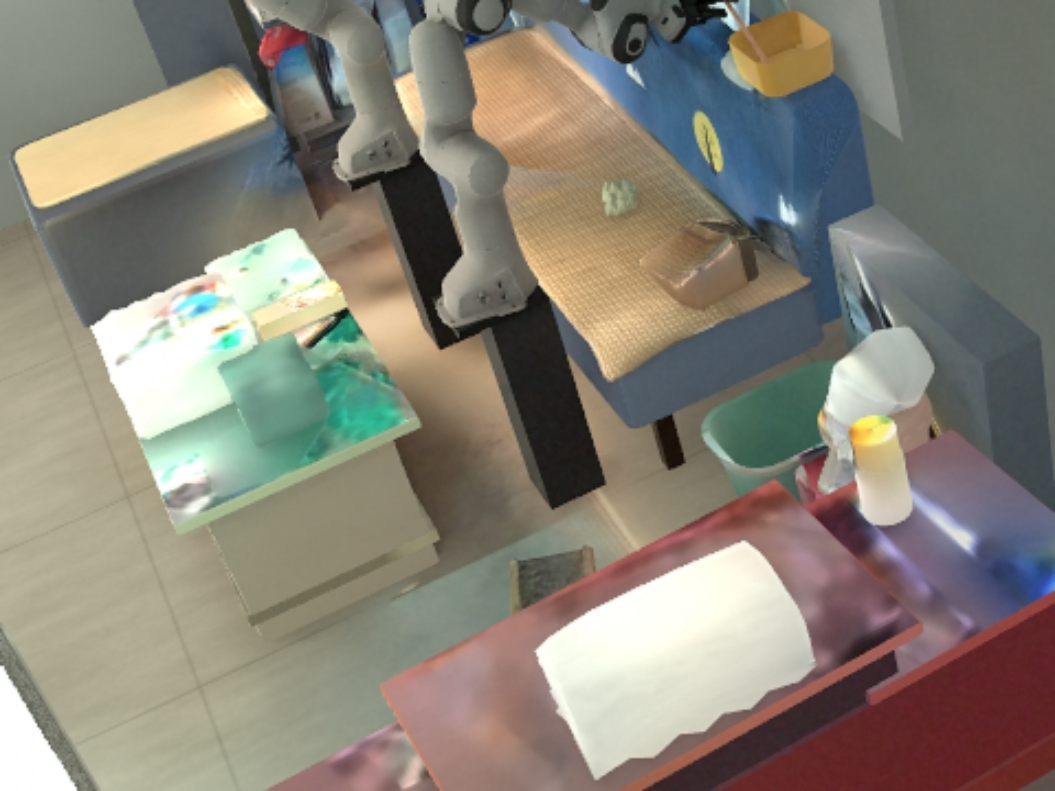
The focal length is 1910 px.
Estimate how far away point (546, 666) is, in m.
2.99
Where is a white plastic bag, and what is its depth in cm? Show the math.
Position in the image: (904, 370)
Edges: (835, 419), (922, 343)
Apparent span = sqrt((922 - 835)^2 + (419 - 343)^2) = 116 px
Physical span: about 23.8 cm
Depth = focal length * physical span / apparent span = 1910 * 23.8 / 116 = 391.9 cm
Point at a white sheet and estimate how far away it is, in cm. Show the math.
Position in the image: (724, 653)
Edges: (560, 714), (790, 599)
Apparent span = sqrt((790 - 560)^2 + (714 - 599)^2) = 257 px
Physical span: about 39.9 cm
Depth = focal length * physical span / apparent span = 1910 * 39.9 / 257 = 296.5 cm
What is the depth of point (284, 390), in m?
4.00
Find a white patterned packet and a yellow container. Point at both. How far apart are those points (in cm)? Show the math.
White patterned packet: pixel (172, 372), depth: about 408.6 cm
Yellow container: pixel (790, 34), depth: about 418.6 cm
Offset across the image: about 151.8 cm
Depth offset = 418.6 - 408.6 = 10.0 cm
Straight-line distance = sqrt(offset across the image^2 + depth offset^2) = sqrt(151.8^2 + 10.0^2) = 152.1 cm
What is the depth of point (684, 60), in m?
4.48
